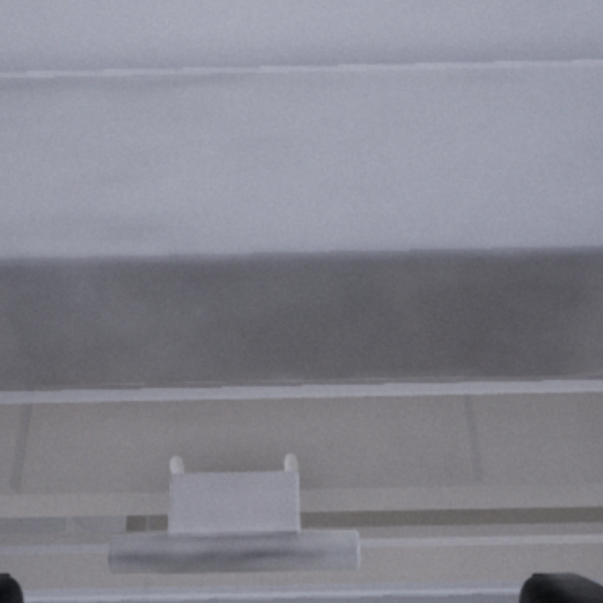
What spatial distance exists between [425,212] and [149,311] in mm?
22

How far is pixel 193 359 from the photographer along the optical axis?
8.0 centimetres

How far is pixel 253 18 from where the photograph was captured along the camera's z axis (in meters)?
0.09

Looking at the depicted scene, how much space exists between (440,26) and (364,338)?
0.03 m

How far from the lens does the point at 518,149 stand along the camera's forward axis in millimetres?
75

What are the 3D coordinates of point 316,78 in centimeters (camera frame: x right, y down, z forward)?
(0.1, -1.8, 7.9)

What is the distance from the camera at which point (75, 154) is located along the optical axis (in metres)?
0.07

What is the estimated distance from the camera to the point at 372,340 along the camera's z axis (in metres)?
0.08

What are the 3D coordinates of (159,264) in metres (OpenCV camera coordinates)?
(-0.010, -0.003, 0.070)

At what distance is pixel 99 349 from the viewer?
0.08 meters

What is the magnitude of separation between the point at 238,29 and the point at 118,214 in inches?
1.02

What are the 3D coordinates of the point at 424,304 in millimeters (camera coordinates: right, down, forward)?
(9, 0, 75)

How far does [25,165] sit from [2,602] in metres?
0.04

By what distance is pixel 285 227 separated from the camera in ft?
0.23

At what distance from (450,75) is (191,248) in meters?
0.03

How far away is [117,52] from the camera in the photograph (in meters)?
0.09

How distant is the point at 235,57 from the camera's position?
86mm
